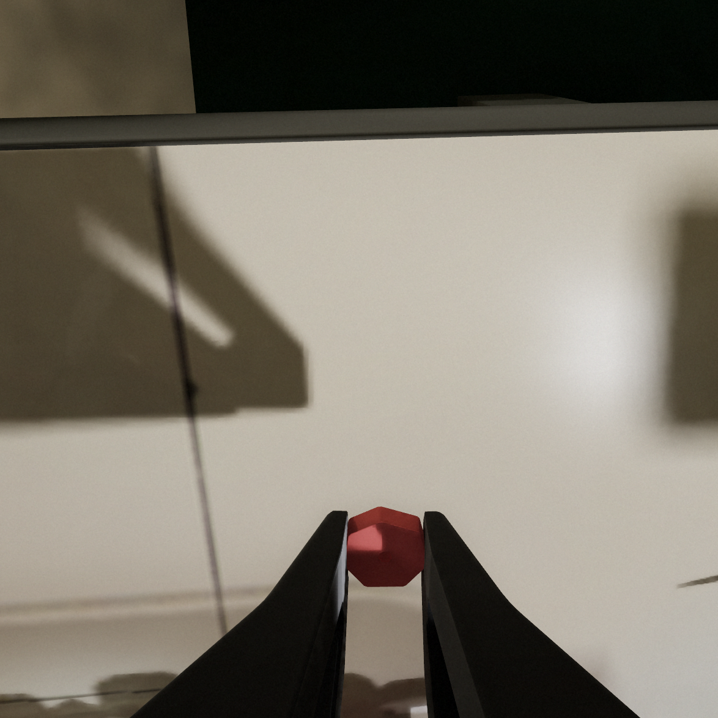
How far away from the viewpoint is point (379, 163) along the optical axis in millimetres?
121

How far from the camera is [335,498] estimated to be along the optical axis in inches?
6.01

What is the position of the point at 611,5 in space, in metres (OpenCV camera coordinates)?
(0.292, -0.408, 0.755)

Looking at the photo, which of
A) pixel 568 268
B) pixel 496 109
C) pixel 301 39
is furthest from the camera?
pixel 301 39

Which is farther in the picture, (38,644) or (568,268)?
(38,644)

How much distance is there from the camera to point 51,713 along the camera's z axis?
0.173 meters

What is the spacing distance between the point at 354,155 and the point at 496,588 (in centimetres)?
7.8

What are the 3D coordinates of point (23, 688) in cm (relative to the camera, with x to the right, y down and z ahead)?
(-8.4, 8.2, 16.8)

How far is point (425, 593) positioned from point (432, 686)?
0.048 feet

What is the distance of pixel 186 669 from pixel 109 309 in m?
0.080

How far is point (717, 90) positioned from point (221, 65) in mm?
600

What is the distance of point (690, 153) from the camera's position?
0.126 m

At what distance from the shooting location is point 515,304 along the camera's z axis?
0.136m

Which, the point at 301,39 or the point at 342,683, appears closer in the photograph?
the point at 342,683

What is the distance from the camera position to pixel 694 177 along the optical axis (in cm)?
12.8

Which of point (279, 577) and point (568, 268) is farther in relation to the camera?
point (279, 577)

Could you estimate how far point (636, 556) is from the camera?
170 millimetres

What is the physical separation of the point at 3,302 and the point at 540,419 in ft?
0.371

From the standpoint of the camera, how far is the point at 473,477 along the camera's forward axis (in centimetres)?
15.4

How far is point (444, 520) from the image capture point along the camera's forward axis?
10.7cm

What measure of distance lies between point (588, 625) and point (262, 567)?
8.9 cm

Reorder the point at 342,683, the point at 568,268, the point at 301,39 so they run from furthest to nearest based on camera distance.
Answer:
the point at 301,39 > the point at 568,268 > the point at 342,683

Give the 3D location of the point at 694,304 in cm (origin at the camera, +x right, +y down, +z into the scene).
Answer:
(7.1, -1.2, 14.0)
